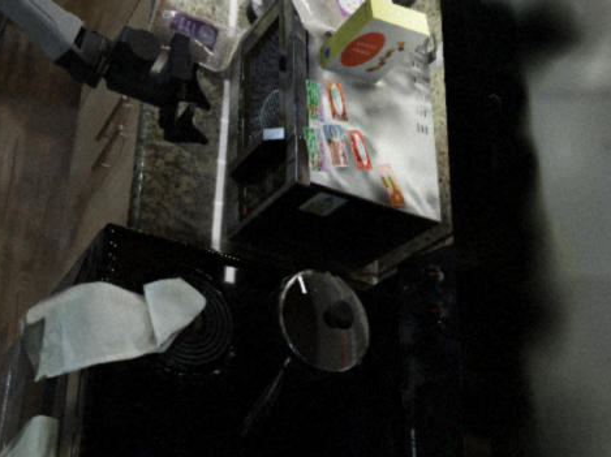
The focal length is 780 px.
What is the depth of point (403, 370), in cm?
144.3
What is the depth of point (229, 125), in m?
1.676
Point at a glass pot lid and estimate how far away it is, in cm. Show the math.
Location: (328, 330)
Endpoints: (300, 273), (349, 370)
Span in pixels = sqrt((349 - 300)^2 + (370 - 273)^2) = 109 px
Actual span: about 20.4 cm
Distance = focal length * actual span / span in pixels = 780 * 20.4 / 109 = 146.0 cm
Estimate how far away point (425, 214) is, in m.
1.494
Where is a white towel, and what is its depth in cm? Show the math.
Location: (145, 323)
Endpoints: (22, 340), (205, 298)
Span in pixels = sqrt((205 - 22)^2 + (340 - 298)^2) = 188 px
Actual span: about 33.5 cm
Distance = focal length * actual span / span in pixels = 780 * 33.5 / 188 = 139.0 cm
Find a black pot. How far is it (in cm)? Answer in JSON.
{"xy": [269, 322], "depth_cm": 144.9}
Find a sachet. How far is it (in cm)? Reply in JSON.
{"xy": [341, 115], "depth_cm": 147.2}
